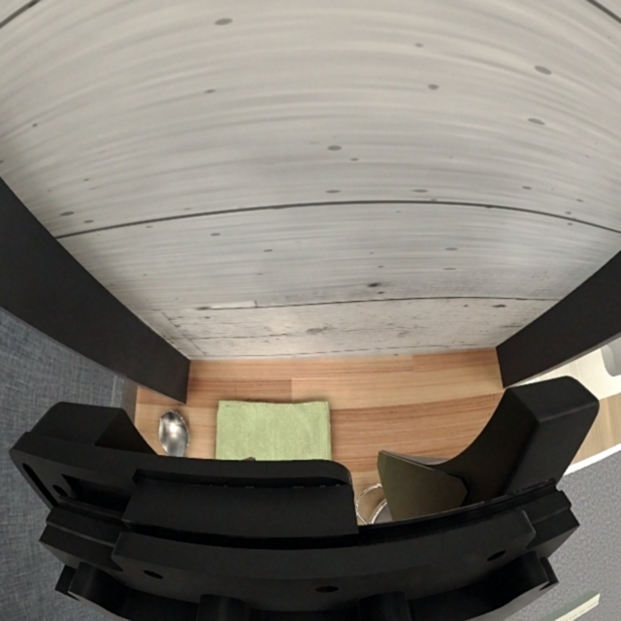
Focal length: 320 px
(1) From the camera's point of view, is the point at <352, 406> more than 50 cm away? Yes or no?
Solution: no
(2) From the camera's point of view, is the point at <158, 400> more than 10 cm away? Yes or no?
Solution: yes
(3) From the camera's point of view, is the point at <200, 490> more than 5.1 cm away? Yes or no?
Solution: no
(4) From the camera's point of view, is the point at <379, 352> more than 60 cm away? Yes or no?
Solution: no
